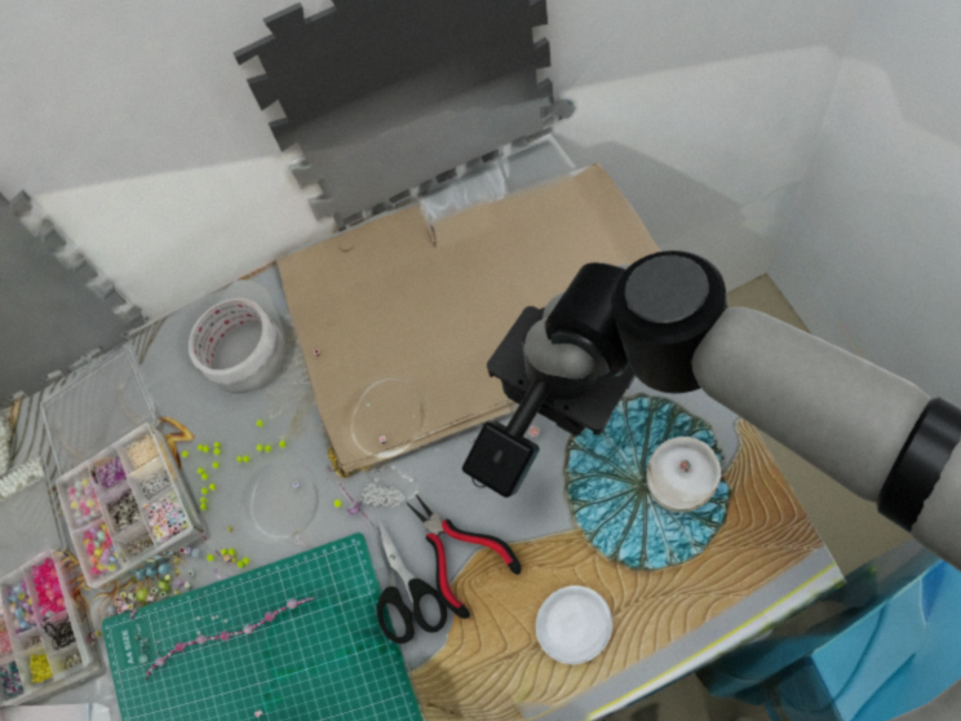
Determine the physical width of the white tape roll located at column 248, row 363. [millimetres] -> 90
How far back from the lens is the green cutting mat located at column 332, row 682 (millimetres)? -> 618
